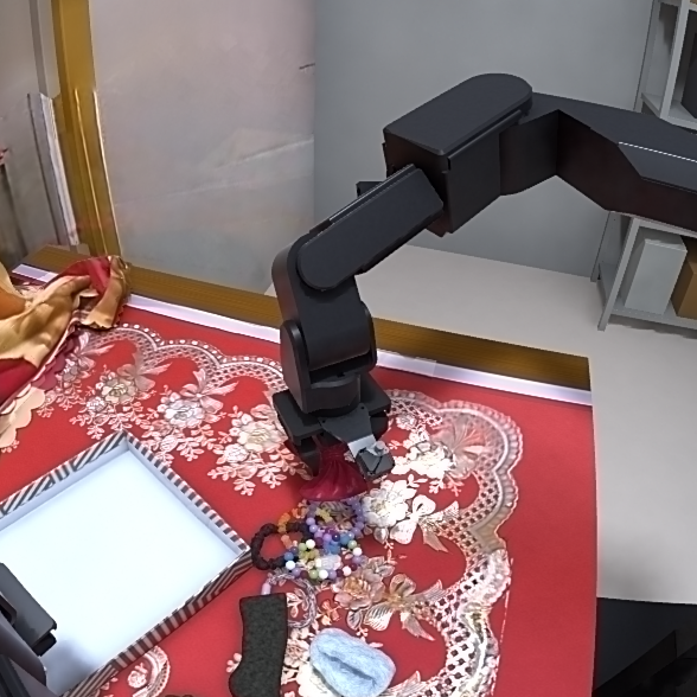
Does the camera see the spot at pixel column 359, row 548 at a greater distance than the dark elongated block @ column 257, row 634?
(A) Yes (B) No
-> A
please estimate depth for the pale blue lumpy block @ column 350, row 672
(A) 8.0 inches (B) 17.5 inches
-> B
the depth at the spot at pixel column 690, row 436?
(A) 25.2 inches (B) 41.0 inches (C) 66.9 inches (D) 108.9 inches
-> C
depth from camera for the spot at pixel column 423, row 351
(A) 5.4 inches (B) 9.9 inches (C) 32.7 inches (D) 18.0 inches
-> C
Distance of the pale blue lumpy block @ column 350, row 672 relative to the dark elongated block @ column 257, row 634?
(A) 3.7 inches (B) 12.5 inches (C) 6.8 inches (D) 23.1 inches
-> A
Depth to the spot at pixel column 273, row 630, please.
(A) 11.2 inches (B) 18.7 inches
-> B
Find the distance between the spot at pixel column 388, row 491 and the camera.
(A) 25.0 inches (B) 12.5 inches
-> A
